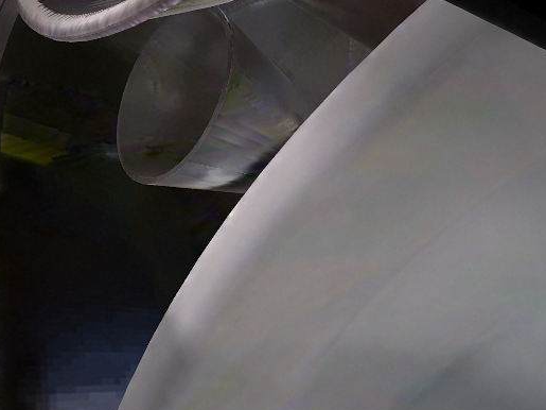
Input: how far is the spot at pixel <230, 80> from the spot at pixel <158, 80> in real life
Use centimeters. A rough figure will do.
Output: 8 cm
Input: how far is the spot at pixel <516, 391> from the spot at pixel <463, 83> in real life
Use centimeters. A rough figure will do.
Output: 8 cm
Input: how far is the spot at pixel <48, 15> from the spot at pixel <297, 325> in real life
Use centimeters. A rough figure will do.
Output: 11 cm
Input: Depth reading at the spot at pixel <158, 80> (centimeters)? A rough figure will do.
Output: 28 cm
